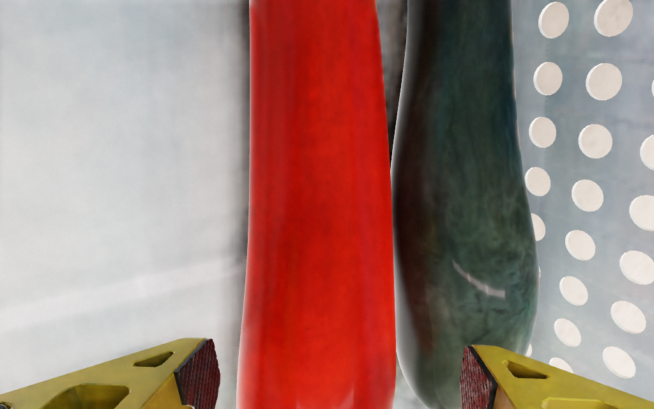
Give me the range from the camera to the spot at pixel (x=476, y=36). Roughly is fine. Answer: 0.10 m.
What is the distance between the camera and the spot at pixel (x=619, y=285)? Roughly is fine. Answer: 0.12 m.
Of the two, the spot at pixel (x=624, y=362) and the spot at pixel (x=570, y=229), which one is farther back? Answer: The spot at pixel (x=624, y=362).
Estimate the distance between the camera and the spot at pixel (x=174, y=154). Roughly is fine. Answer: 0.10 m.
